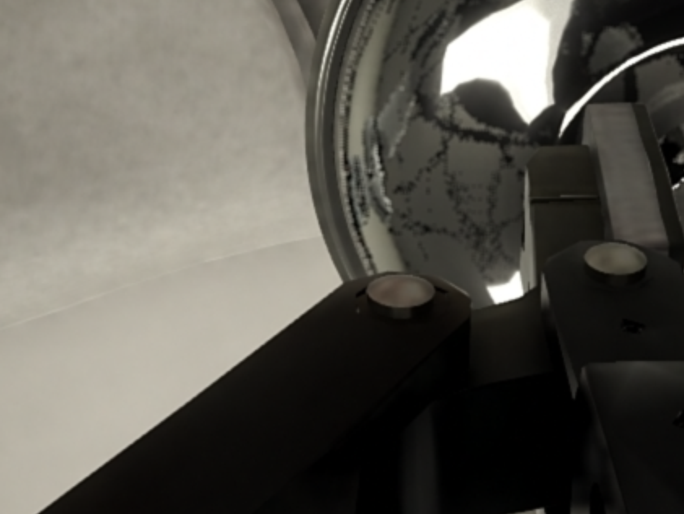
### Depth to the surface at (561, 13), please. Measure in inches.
6.4 inches

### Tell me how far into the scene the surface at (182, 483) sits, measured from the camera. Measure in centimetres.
10.1 centimetres

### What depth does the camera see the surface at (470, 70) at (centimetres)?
16.8 centimetres

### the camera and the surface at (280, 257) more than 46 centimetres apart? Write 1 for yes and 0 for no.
0

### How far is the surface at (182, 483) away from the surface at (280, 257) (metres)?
0.221 metres

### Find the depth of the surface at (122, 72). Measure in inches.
10.4 inches

